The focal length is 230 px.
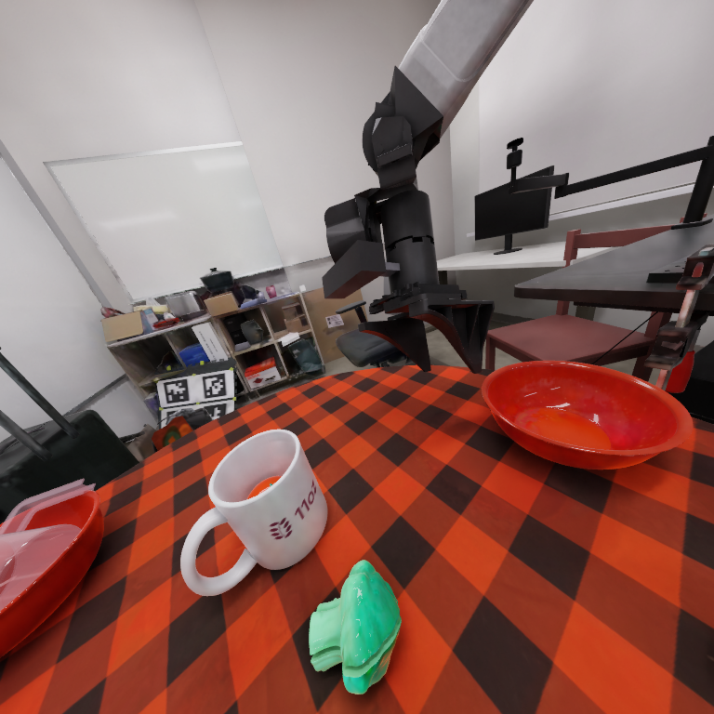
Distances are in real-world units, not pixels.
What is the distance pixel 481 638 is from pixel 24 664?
0.371m

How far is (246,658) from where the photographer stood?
16.5 cm

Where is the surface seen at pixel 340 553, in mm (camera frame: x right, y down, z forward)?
(-15, 184, 211)

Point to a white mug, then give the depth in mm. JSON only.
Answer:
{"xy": [291, 516], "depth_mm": 194}

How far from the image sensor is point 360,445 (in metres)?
0.325

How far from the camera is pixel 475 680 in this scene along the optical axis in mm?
137

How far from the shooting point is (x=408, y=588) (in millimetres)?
179

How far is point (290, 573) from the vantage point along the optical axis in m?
0.206

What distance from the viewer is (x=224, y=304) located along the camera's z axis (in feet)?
5.649

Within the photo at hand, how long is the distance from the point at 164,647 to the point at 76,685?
0.063 meters

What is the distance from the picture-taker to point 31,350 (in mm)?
1142

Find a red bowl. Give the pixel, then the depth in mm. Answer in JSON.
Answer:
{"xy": [563, 405], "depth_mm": 302}

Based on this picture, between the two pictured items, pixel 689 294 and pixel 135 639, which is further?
pixel 689 294

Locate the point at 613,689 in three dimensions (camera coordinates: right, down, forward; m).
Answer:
(0.142, 0.184, 0.125)

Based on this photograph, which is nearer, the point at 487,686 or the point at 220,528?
the point at 487,686

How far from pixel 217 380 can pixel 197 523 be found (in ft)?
6.037

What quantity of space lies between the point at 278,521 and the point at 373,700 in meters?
0.116

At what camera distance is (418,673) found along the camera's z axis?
0.144 metres
